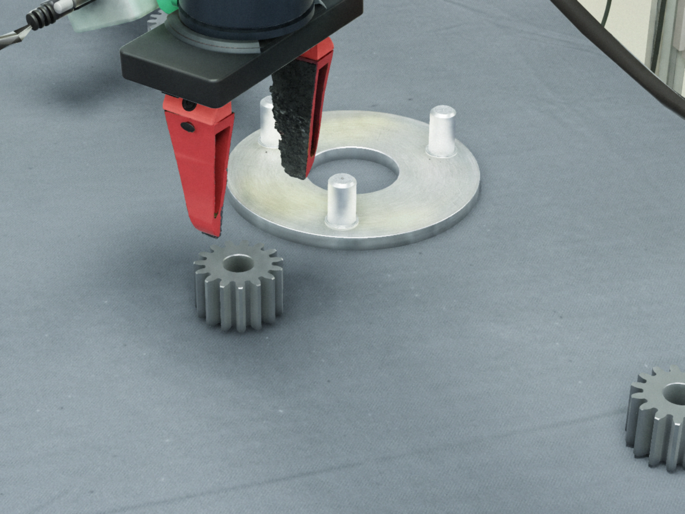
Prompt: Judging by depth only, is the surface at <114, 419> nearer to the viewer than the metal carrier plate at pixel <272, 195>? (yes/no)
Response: Yes.

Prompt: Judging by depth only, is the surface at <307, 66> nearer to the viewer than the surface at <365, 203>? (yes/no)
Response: Yes.

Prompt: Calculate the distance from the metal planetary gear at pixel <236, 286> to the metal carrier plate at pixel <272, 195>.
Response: 116 mm.

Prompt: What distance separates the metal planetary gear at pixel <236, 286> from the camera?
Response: 782 mm.

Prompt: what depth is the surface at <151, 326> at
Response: 800 mm.

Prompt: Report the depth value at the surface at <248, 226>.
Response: 876 mm.

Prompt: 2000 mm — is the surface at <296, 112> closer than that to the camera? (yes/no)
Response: Yes.

